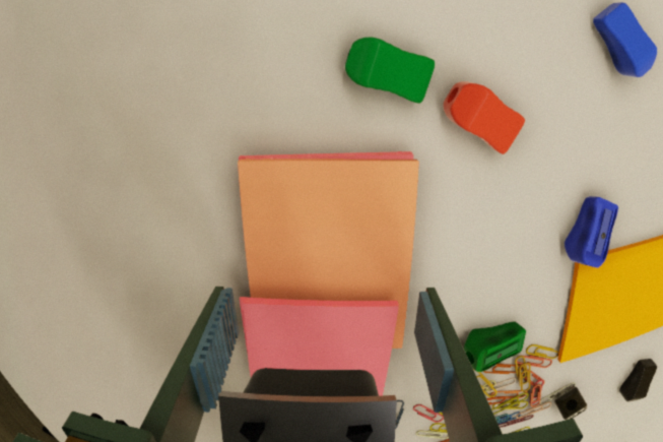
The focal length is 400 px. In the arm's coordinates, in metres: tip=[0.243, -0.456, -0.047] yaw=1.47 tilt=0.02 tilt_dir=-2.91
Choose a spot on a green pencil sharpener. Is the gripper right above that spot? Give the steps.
Green pencil sharpener: at (361, 60)
Going straight down, the gripper lands at: (326, 282)
Offset right in the picture: about 0.014 m
Offset up in the picture: about 0.100 m
Picture right, in the arm's axes = (cos(yaw), sin(yaw)) = (cos(1.47), sin(1.47)) = (0.101, 0.995)
Picture up, in the arm's axes = (-sin(yaw), cos(yaw)) = (-0.995, 0.101)
Move = offset right * picture right + offset up * picture up = 0.014 * (0.101, 0.995) + 0.100 * (-0.995, 0.101) = (-0.098, 0.024) m
New position = tip + move = (0.243, -0.456) + (-0.098, 0.024) = (0.145, -0.432) m
Distance to move = sqrt((-0.098)^2 + 0.024^2) = 0.101 m
Lined up (within 0.02 m)? 0.101 >= 0.02, so no
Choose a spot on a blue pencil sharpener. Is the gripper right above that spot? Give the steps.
Blue pencil sharpener: at (593, 241)
Going straight down, the gripper lands at: (326, 282)
Offset right in the picture: about 0.135 m
Offset up in the picture: about 0.019 m
Picture right, in the arm's axes = (cos(yaw), sin(yaw)) = (cos(1.47), sin(1.47)) = (0.101, 0.995)
Picture up, in the arm's axes = (-sin(yaw), cos(yaw)) = (-0.995, 0.101)
Move = offset right * picture right + offset up * picture up = 0.135 * (0.101, 0.995) + 0.019 * (-0.995, 0.101) = (-0.005, 0.136) m
New position = tip + move = (0.243, -0.456) + (-0.005, 0.136) = (0.238, -0.320) m
Distance to move = sqrt((-0.005)^2 + 0.136^2) = 0.136 m
Lined up (within 0.02 m)? 0.136 >= 0.02, so no
